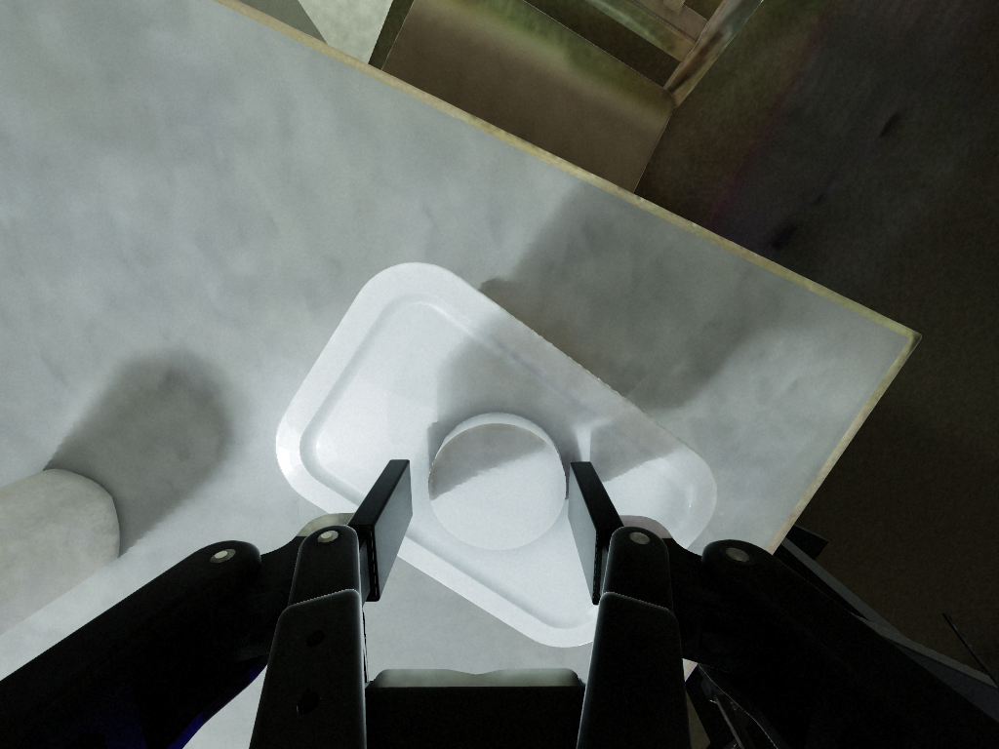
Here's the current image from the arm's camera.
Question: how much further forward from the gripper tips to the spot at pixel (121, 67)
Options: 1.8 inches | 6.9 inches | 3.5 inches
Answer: 6.9 inches

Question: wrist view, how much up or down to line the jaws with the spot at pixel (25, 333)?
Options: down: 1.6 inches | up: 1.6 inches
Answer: up: 1.6 inches

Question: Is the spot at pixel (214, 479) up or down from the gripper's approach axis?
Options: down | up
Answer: down

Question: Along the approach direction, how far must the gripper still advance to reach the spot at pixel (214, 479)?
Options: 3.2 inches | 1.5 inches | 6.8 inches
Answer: 6.8 inches

